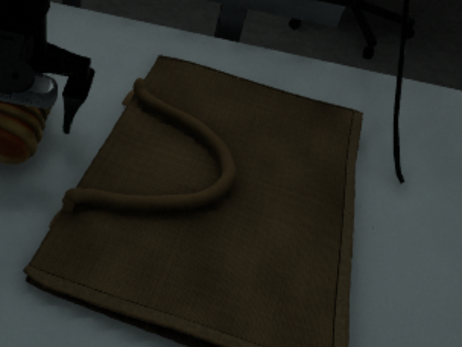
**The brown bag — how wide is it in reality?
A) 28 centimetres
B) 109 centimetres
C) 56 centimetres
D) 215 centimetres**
A

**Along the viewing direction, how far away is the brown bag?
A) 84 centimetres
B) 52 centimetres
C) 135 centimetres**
B

